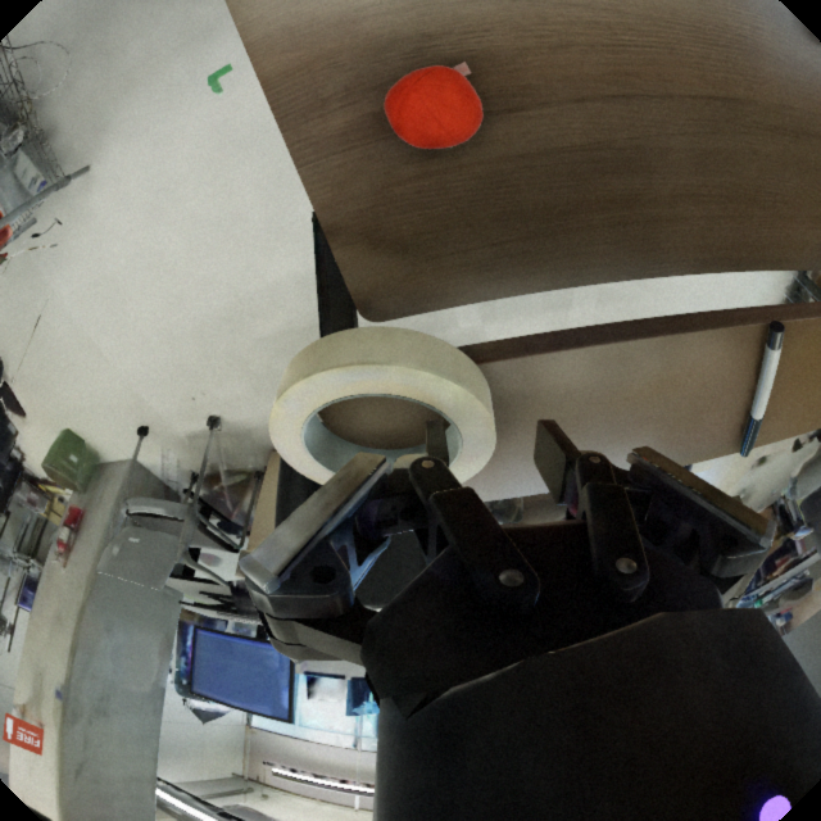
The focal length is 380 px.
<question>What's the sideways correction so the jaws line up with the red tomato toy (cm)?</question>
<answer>It comes to 2.6 cm to the left.</answer>
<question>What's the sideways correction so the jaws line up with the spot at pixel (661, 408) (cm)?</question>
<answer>It comes to 11.7 cm to the right.</answer>
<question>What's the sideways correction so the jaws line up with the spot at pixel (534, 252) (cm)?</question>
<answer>It comes to 5.4 cm to the right.</answer>
